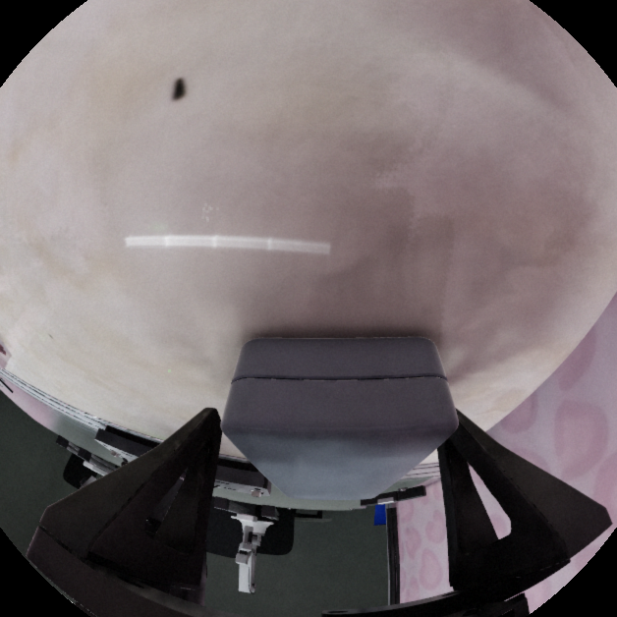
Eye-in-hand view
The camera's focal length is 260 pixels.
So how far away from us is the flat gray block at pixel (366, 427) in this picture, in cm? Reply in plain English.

The flat gray block at pixel (366, 427) appears at a camera distance of 5.8 cm.

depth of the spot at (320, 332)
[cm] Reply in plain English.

The image puts the spot at (320, 332) at a depth of 8.2 cm.

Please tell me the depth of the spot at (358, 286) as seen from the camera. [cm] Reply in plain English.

The range from the camera to the spot at (358, 286) is 6.9 cm.

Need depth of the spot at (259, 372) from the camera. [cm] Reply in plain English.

By my estimate, the spot at (259, 372) is 7.1 cm from the camera.

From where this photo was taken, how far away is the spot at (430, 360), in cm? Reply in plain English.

The camera sees the spot at (430, 360) at a depth of 7.1 cm.

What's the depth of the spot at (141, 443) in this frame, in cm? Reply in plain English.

The distance from the camera to the spot at (141, 443) comes out to 20.7 cm.

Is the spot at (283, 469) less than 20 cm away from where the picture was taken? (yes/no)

yes

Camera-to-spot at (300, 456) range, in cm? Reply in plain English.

The range from the camera to the spot at (300, 456) is 7.5 cm.

